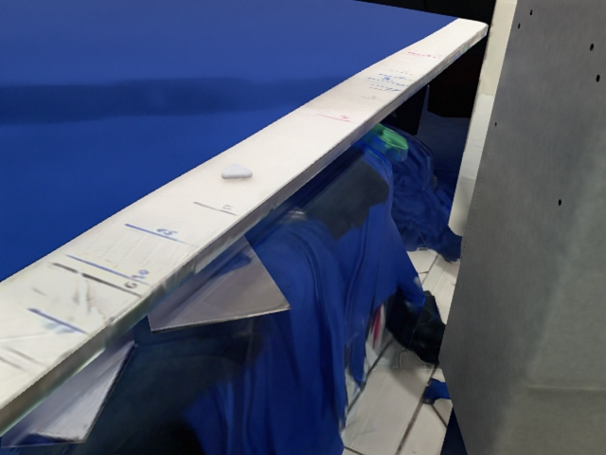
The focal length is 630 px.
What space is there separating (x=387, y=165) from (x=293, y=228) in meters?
0.42

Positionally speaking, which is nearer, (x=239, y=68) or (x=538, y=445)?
(x=538, y=445)

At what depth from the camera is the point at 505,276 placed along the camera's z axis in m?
0.46

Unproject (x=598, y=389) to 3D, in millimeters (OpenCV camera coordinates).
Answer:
(201, 110, 430)

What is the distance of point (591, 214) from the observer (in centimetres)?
35.9

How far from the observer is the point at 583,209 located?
1.180ft

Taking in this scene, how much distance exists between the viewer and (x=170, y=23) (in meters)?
1.07

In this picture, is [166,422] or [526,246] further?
[166,422]

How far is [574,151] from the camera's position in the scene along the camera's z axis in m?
0.37

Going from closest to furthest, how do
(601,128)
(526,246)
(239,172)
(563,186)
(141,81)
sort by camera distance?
(601,128), (563,186), (526,246), (239,172), (141,81)

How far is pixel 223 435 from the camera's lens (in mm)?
884

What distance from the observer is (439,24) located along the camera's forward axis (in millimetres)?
1247

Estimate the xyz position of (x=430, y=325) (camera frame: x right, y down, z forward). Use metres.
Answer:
(0.352, 0.271, 1.748)

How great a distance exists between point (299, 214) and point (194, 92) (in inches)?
16.52

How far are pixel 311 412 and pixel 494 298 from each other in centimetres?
70.5

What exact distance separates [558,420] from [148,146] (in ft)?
1.38

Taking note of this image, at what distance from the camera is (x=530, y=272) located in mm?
418
